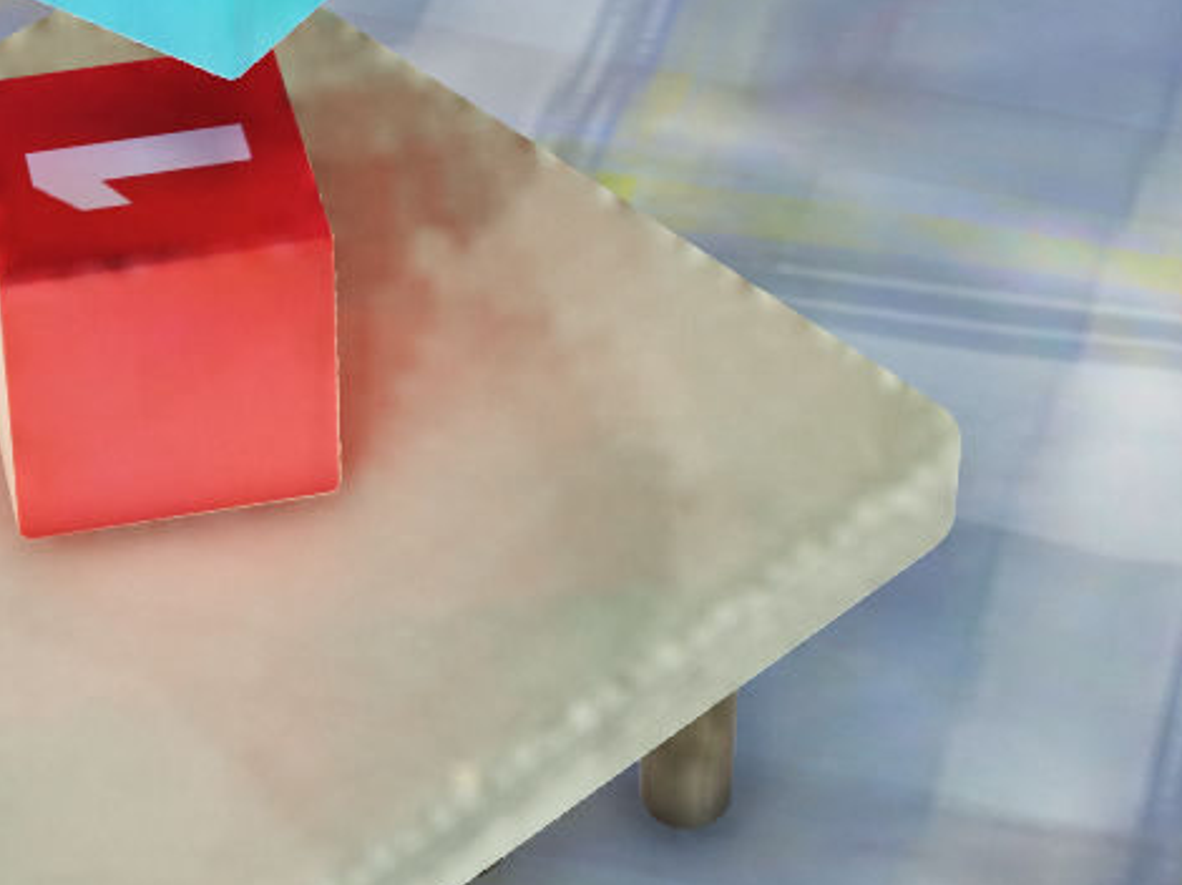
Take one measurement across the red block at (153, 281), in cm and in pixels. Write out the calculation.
Actual span ≈ 4.1 cm
Opposite edges: (123, 63), (186, 515)
Span in pixels = √((186 - 123)² + (515 - 63)²) = 456 px
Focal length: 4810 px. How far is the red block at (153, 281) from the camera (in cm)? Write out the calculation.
Distance = focal length × actual span / span in pixels = 4810 × 4.1 / 456 = 43.2 cm
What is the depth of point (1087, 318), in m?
0.528
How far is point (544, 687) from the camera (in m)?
0.418
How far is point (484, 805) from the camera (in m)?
0.411
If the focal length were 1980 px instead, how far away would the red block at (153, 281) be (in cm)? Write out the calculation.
Distance = focal length × actual span / span in pixels = 1980 × 4.1 / 456 = 17.8 cm
